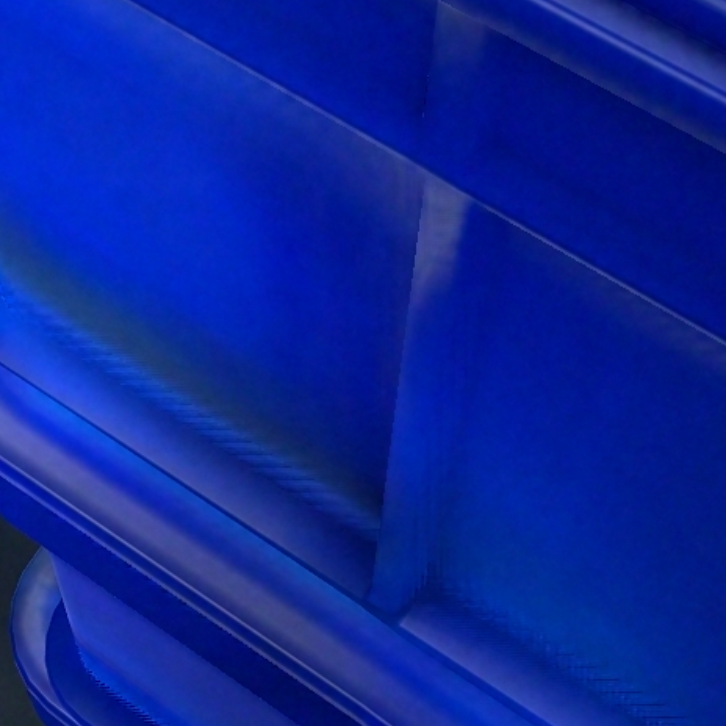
The blue floor crate at pixel (180, 687) — depth?
Approx. 333 millimetres.
Work out which of the surface at (708, 188) and the surface at (155, 704) is closer to the camera.
The surface at (708, 188).
How far does the camera sit from the surface at (409, 46)?
Approx. 139 millimetres.
Given 110 millimetres, is the surface at (5, 263) nearer the camera than that?
No.
The surface at (21, 359) from the blue floor crate at pixel (180, 687), distance?
Approx. 99 millimetres.
